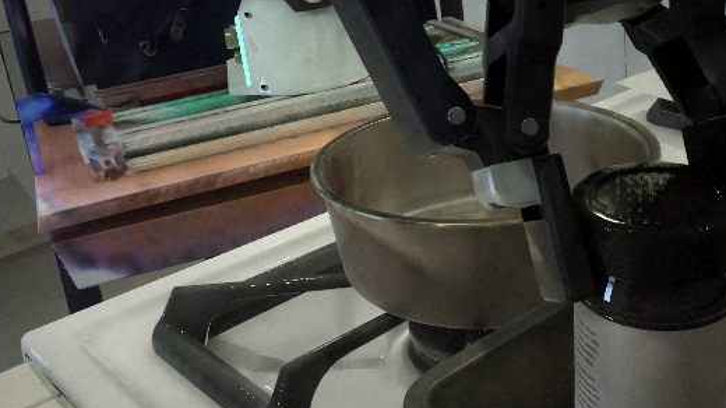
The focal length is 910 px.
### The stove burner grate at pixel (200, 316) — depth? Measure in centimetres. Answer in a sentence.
The camera is separated from the stove burner grate at pixel (200, 316) by 45.5 centimetres.

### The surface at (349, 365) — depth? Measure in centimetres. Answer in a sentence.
The camera is separated from the surface at (349, 365) by 47.8 centimetres.

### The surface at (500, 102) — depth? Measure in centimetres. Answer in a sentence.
The camera is separated from the surface at (500, 102) by 24.5 centimetres.

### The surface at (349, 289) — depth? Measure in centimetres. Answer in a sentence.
The camera is separated from the surface at (349, 289) by 51.8 centimetres.

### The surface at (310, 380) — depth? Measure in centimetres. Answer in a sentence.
The camera is separated from the surface at (310, 380) by 38.3 centimetres.

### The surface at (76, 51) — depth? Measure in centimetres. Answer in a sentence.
The camera is separated from the surface at (76, 51) by 119.8 centimetres.

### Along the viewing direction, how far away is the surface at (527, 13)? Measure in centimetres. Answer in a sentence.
The surface at (527, 13) has a depth from the camera of 22.0 centimetres.

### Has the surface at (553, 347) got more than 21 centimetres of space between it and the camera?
Yes

